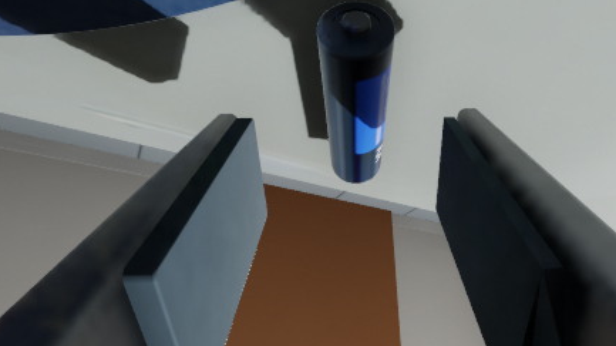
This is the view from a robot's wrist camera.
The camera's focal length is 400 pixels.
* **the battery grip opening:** 1.3 cm
